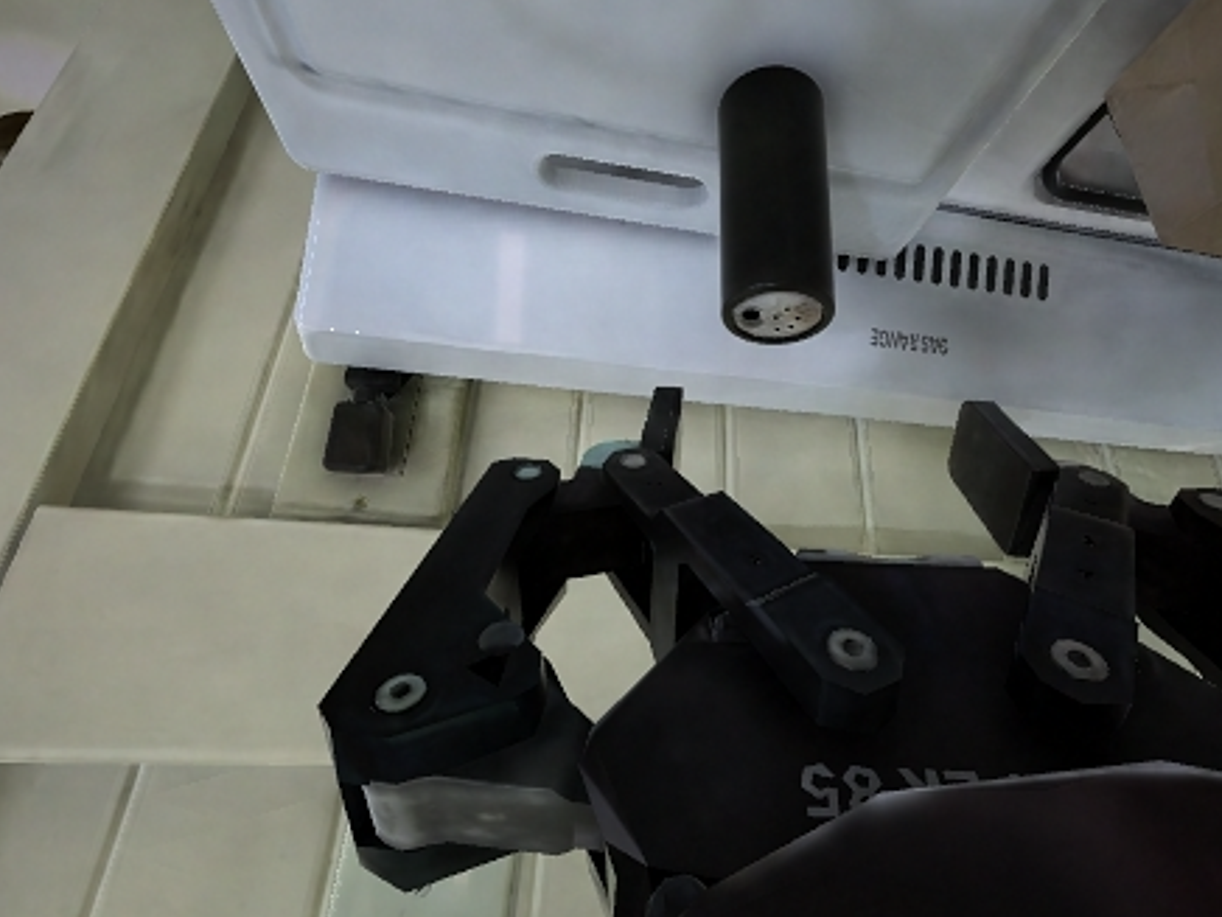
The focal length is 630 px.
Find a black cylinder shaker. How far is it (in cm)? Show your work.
Position in the image: (755, 172)
Edges: (773, 65), (778, 344)
Size in the image = √((778 − 773)² + (344 − 65)²) = 279 px
True size ≈ 9.9 cm
Depth = focal length × true size ÷ size in the image = 630 × 9.9 ÷ 279 = 22.4 cm
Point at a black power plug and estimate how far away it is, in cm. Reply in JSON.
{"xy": [365, 416], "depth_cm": 30.4}
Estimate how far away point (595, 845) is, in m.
0.070
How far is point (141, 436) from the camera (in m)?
0.315
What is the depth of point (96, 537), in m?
0.276
